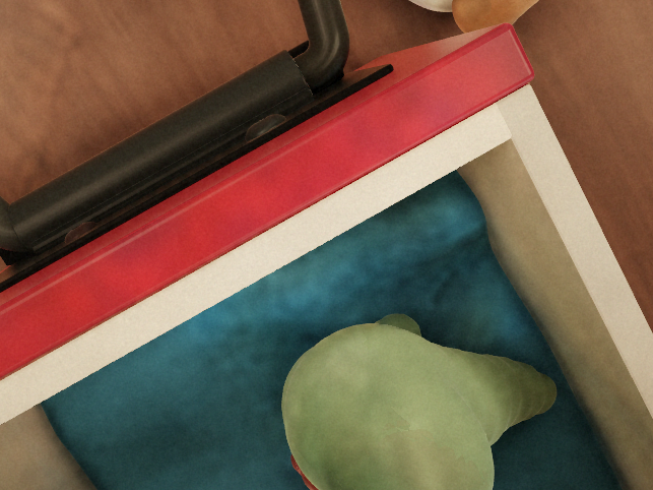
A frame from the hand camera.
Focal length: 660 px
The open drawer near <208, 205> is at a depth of 4 in.
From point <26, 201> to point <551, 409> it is 5 in.
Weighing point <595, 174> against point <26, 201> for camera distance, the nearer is point <26, 201>.
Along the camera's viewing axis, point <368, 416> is 4 in out.
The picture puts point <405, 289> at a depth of 6 in.
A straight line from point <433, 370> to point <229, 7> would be 4 in long.
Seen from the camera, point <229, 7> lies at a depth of 6 in.
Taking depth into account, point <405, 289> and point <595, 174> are 3 in apart.
